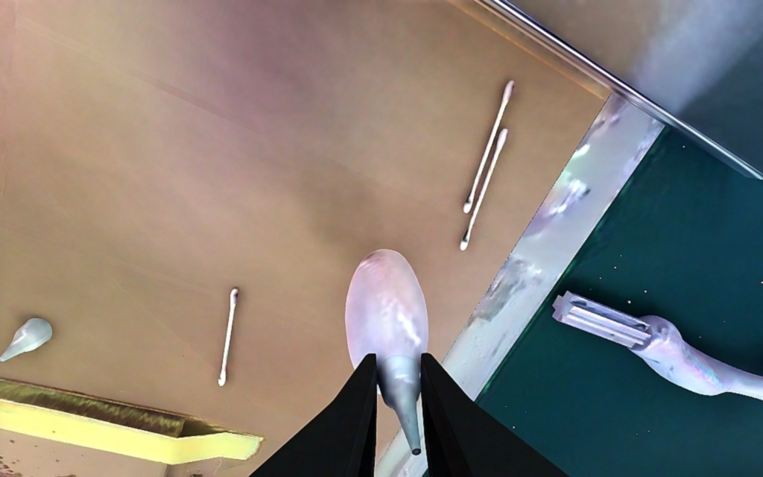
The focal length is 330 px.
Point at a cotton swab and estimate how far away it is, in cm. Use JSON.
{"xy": [502, 134], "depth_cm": 17.7}
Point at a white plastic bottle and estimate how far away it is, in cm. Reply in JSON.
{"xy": [375, 326], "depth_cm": 11.4}
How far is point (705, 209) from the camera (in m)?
0.223
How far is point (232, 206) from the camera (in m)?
0.181
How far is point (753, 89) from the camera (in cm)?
11.7
